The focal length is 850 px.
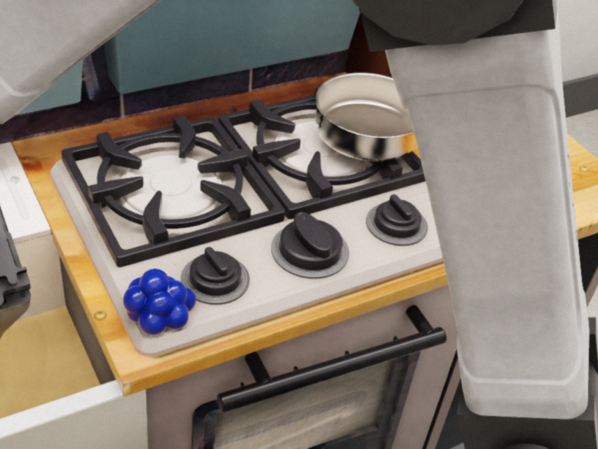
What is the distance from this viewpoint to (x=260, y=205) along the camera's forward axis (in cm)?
71.8

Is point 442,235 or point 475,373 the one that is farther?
point 475,373

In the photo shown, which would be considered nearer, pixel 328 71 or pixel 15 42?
pixel 15 42

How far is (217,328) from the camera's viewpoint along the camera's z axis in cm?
62.0

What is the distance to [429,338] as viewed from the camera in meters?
0.715

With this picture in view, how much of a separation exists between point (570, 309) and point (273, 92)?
1.819ft

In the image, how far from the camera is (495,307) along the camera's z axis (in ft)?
1.209

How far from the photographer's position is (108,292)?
640mm

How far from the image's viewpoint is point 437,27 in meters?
0.271

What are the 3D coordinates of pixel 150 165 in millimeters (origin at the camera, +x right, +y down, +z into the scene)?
(-128, -50, 731)

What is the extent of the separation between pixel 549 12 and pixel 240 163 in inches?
18.92

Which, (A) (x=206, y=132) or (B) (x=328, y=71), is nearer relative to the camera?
(A) (x=206, y=132)

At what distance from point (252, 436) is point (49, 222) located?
0.269 metres

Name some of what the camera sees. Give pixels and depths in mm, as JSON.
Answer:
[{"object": "blue fruit", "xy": [144, 301], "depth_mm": 597}, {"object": "knob", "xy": [222, 288], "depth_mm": 628}]

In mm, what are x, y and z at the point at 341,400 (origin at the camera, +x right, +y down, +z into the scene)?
(40, 167, 806)

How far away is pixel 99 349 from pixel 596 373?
0.374 meters

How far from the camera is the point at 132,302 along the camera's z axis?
0.595 meters

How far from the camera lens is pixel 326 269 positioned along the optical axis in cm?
66.5
